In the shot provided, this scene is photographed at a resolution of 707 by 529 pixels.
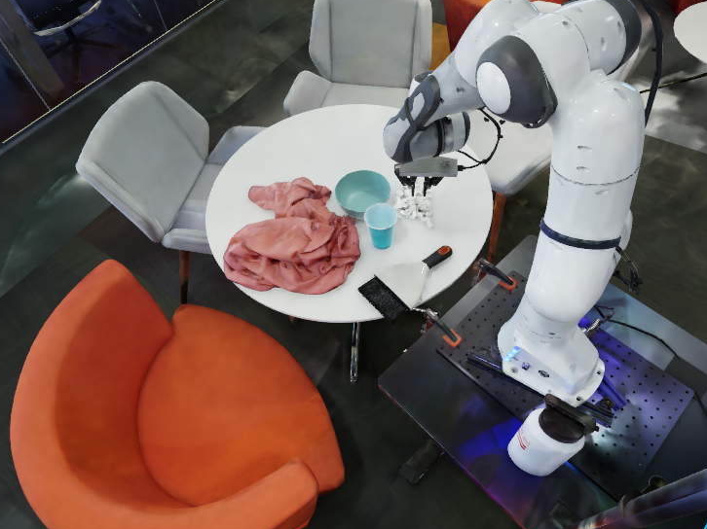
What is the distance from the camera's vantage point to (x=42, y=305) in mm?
2267

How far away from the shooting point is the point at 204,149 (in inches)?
80.39

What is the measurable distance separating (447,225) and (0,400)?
1980 mm

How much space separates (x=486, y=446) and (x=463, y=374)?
15.9 cm

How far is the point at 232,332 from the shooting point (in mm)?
1644

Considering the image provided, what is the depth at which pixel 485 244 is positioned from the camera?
2299mm

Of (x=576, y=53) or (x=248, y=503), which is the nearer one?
(x=576, y=53)

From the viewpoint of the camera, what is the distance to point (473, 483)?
1713 millimetres

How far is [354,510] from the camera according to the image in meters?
1.690

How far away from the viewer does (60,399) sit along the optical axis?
4.024 ft

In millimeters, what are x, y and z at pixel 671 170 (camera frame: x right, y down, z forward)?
(1644, -486, 2486)

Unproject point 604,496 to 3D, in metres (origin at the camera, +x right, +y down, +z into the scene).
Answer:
(0.481, 0.446, 0.927)

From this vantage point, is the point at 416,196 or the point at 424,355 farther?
the point at 416,196

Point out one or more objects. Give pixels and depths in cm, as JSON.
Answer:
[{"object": "red cloth", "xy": [302, 245], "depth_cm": 132.1}, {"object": "white bottle", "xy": [535, 455], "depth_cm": 86.3}, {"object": "teal bowl", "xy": [354, 195], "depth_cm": 151.9}, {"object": "orange chair", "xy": [84, 439], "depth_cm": 123.7}, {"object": "brush", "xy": [390, 293], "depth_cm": 129.1}, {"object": "blue plastic cup", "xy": [380, 234], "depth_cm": 132.9}]

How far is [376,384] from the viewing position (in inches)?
76.47

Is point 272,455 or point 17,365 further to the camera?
point 17,365

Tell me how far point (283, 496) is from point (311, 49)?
6.250 ft

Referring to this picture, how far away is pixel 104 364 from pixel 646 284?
7.060 ft
